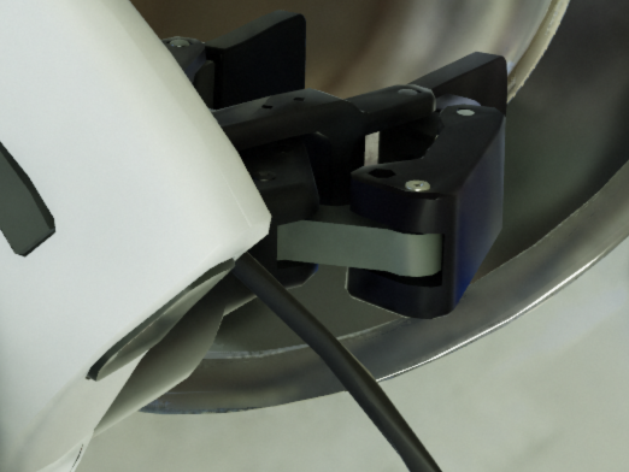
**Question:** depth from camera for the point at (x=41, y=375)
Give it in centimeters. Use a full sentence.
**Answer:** Measured from the camera, the point at (x=41, y=375) is 66.5 centimeters away.

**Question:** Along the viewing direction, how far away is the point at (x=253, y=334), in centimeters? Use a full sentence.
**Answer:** Measured from the camera, the point at (x=253, y=334) is 98.7 centimeters away.

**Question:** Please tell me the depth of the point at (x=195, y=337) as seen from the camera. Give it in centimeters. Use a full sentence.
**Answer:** The point at (x=195, y=337) appears at a camera distance of 74.2 centimeters.

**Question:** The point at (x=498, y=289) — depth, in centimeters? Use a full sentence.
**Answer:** Measured from the camera, the point at (x=498, y=289) is 87.0 centimeters away.

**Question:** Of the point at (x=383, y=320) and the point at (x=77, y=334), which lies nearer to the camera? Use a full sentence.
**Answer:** Comparing the point at (x=383, y=320) and the point at (x=77, y=334), the smaller distance from the camera belongs to the point at (x=77, y=334).

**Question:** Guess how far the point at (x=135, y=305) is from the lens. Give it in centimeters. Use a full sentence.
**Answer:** The camera's distance to the point at (x=135, y=305) comes out to 65.8 centimeters.

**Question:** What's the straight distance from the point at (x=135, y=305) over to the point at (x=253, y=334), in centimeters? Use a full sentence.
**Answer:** The real-world distance between the point at (x=135, y=305) and the point at (x=253, y=334) is approximately 33.0 centimeters.

